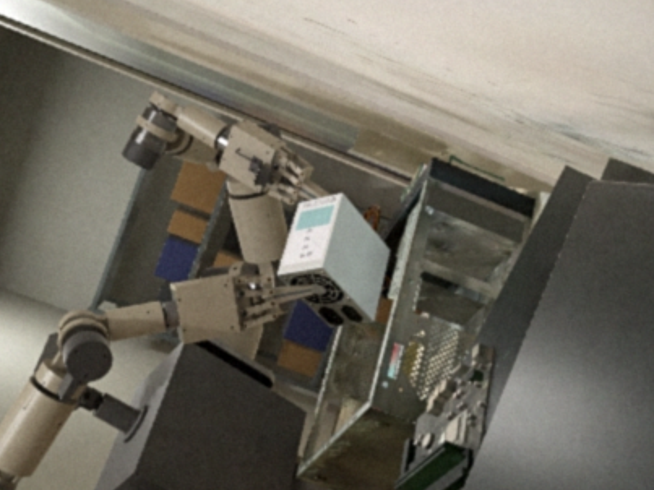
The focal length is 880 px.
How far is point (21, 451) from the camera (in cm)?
111.8
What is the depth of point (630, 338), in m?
0.48
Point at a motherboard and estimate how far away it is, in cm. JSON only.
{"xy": [447, 416], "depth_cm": 98.9}
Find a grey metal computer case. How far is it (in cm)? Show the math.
Location: (438, 262)
Endpoints: (329, 488), (482, 177)
Apparent size = √((482 − 329)² + (488 − 177)²) = 347 px
Actual size ≈ 54.7 cm
Depth = focal length × actual size / apparent size = 880 × 54.7 / 347 = 138.7 cm
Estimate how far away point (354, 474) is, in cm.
136.1
